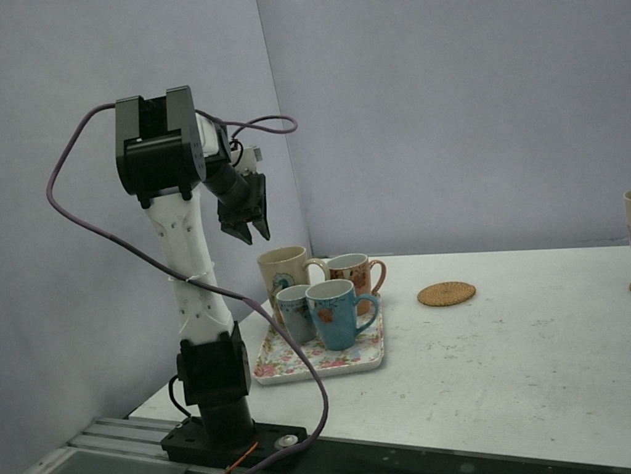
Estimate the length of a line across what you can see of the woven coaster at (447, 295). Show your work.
Real span ~ 11.0 cm
Edge pixels: (417, 297), (476, 290)
Span in pixels = sqrt((476 - 417)**2 + (297 - 290)**2) = 59 px
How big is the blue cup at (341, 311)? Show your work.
Real span ~ 11.0 cm
Edge pixels: (314, 323), (376, 298)
Span in pixels = sqrt((376 - 314)**2 + (323 - 298)**2) = 67 px
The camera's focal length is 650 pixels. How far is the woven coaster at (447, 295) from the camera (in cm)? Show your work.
Depth = focal length * real span / span in pixels = 650 * 11.0 / 59 = 121.2 cm
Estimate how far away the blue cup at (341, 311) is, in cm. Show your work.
Depth = focal length * real span / span in pixels = 650 * 11.0 / 67 = 106.7 cm
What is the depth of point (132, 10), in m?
1.155
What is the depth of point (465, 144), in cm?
139.8
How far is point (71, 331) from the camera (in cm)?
100.2
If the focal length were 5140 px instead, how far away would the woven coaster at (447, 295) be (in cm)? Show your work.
Depth = focal length * real span / span in pixels = 5140 * 11.0 / 59 = 958.3 cm
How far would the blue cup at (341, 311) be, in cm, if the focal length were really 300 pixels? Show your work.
Depth = focal length * real span / span in pixels = 300 * 11.0 / 67 = 49.3 cm
